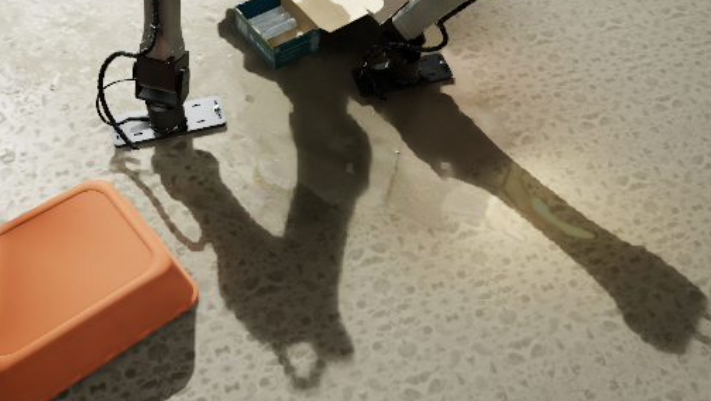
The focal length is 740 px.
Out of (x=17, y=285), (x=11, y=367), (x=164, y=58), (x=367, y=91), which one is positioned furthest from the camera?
(x=367, y=91)

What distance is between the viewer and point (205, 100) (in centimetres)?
141.4

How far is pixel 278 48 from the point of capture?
4.727 feet

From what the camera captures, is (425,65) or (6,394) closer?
(6,394)

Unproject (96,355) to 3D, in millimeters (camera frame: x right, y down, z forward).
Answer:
(-374, 225, 1116)

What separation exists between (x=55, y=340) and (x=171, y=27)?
0.52 meters

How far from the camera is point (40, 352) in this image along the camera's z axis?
104.1 cm

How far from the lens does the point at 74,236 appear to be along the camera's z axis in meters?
1.14

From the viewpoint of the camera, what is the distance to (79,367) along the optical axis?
1.11m

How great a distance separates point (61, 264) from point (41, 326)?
0.10 m

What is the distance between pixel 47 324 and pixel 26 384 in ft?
0.28

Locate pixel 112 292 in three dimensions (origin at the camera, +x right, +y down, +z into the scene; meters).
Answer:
(-0.345, 0.132, 1.092)

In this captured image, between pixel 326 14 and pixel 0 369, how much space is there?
859mm

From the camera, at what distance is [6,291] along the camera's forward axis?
1.09 m

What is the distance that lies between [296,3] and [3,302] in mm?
782

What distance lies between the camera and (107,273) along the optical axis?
3.638 feet

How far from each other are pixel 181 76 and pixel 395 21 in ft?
1.28

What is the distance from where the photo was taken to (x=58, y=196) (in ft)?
3.85

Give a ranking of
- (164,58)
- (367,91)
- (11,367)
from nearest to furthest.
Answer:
(11,367), (164,58), (367,91)

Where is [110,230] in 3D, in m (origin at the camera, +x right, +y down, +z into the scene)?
(-0.365, 0.045, 1.149)

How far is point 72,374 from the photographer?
110.7cm

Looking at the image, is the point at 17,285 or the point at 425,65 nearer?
the point at 17,285
